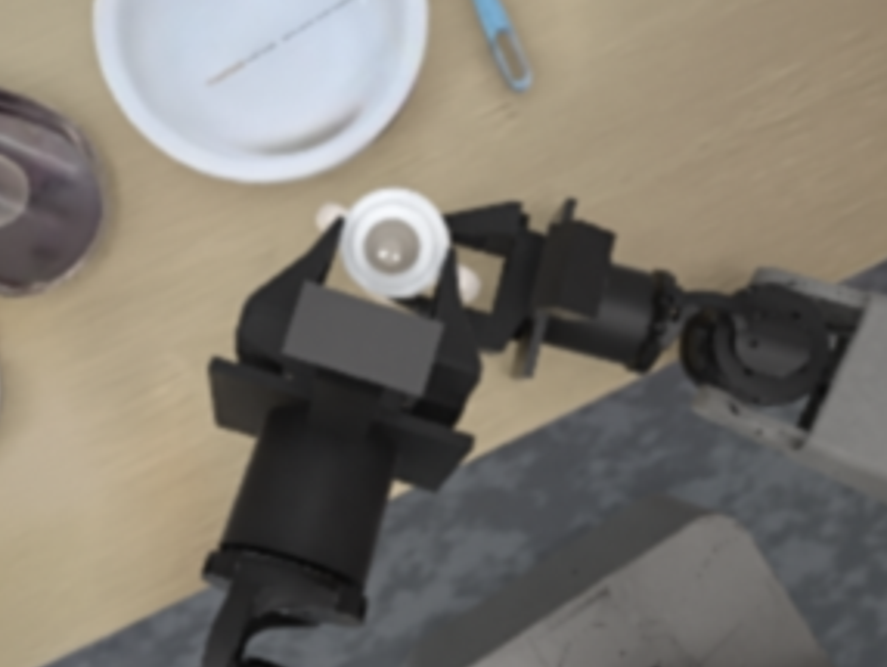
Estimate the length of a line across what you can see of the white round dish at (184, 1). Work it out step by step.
True span ≈ 19.9 cm
Edge pixels: (93, 20), (427, 20)
Apparent span = 427 - 93 = 334 px
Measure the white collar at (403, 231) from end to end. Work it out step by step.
True span ≈ 4.8 cm
Edge pixels: (356, 279), (430, 205)
Apparent span = √((430 - 356)² + (279 - 205)²) = 105 px
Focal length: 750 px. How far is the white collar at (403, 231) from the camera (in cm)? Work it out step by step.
Depth = focal length · true span / apparent span = 750 · 4.8 / 105 = 34.3 cm
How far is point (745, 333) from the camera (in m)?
0.400
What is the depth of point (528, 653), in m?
0.948
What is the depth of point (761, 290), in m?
0.408
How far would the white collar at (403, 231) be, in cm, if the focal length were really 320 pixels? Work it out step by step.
Depth = focal length · true span / apparent span = 320 · 4.8 / 105 = 14.6 cm
